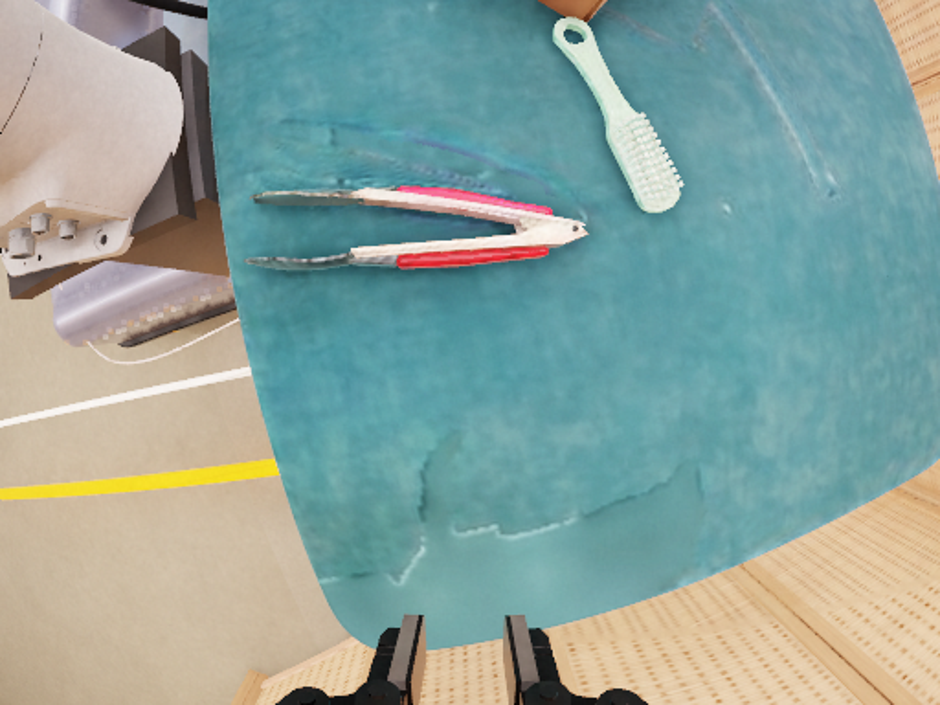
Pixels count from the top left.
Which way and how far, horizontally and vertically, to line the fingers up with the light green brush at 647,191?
12.0 cm right, 19.5 cm up

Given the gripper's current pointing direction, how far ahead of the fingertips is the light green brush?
16.4 cm

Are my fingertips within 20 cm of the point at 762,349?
no

